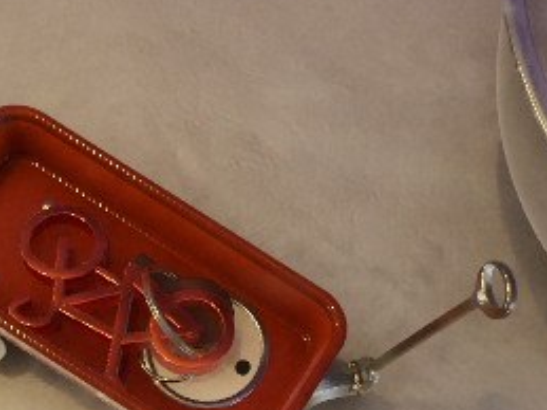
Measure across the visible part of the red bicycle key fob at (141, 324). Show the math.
True size ≈ 5.5 cm
Endpoints: (19, 245), (213, 370)
Apparent size = √((213 − 19)² + (370 − 245)²) = 231 px
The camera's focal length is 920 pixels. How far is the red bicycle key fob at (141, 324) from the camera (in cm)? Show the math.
Distance = focal length × true size / apparent size = 920 × 5.5 / 231 = 21.9 cm
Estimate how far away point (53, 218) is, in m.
0.224
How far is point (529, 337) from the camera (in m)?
0.271
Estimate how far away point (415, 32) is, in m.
0.308
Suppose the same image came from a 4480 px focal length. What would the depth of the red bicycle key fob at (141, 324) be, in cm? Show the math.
Distance = focal length × true size / apparent size = 4480 × 5.5 / 231 = 106.7 cm
